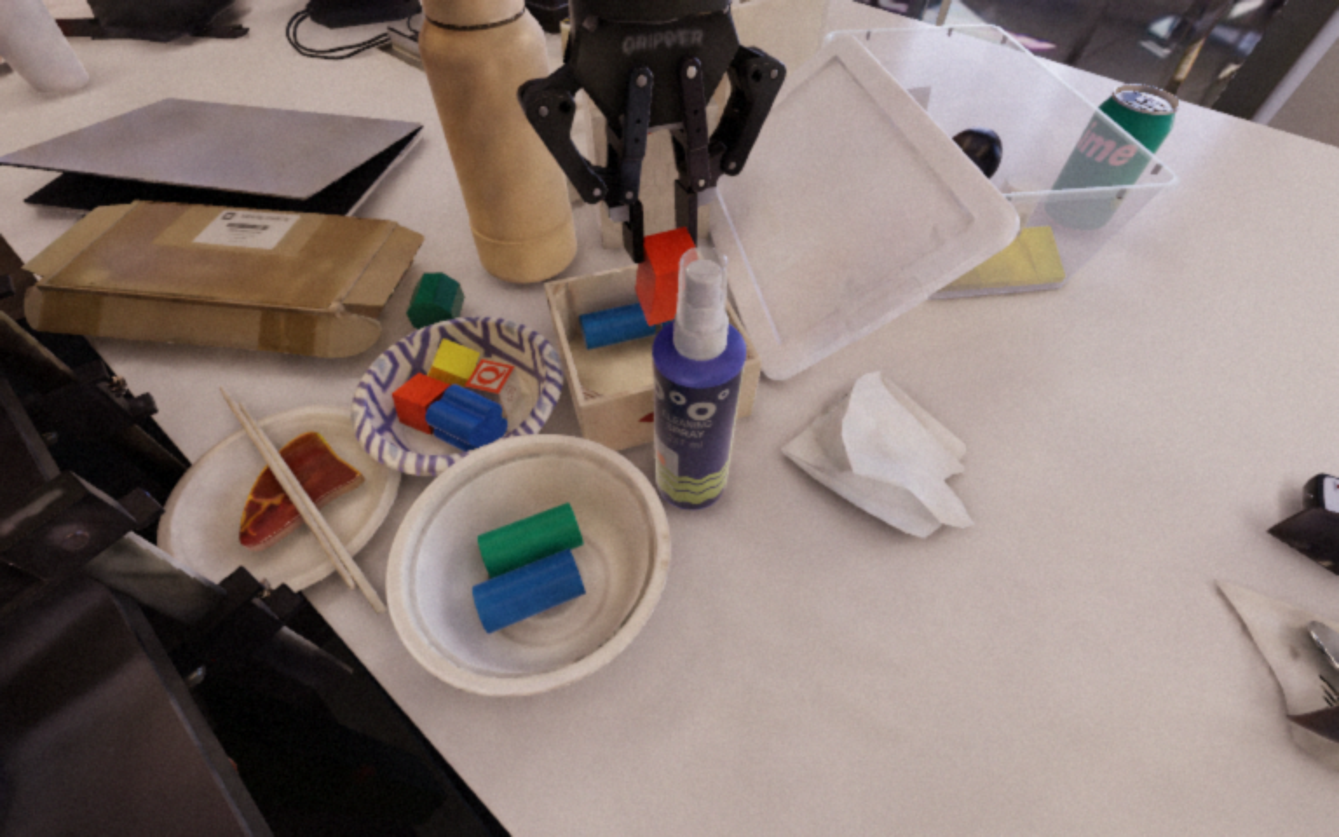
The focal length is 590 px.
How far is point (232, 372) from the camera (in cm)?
48.3
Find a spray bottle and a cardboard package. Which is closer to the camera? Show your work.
Spray bottle: at (705, 396), depth ≈ 30.5 cm
Cardboard package: at (276, 271), depth ≈ 49.0 cm
Comparison: 30.5 < 49.0
Answer: spray bottle
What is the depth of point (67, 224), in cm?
60.7
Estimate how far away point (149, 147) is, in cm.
61.2
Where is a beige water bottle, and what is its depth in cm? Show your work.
Pixel: (529, 206)
Endpoints: (479, 24), (519, 282)
Apparent size = √((519 - 479)² + (282 - 24)²) = 261 px
Real size ≈ 20.0 cm
Depth = focal length × real size / apparent size = 590 × 20.0 / 261 = 45.2 cm
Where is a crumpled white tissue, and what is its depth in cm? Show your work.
Pixel: (856, 440)
Endpoints: (828, 409), (965, 526)
Apparent size = √((965 - 828)² + (526 - 409)²) = 180 px
Real size ≈ 12.3 cm
Depth = focal length × real size / apparent size = 590 × 12.3 / 180 = 40.3 cm
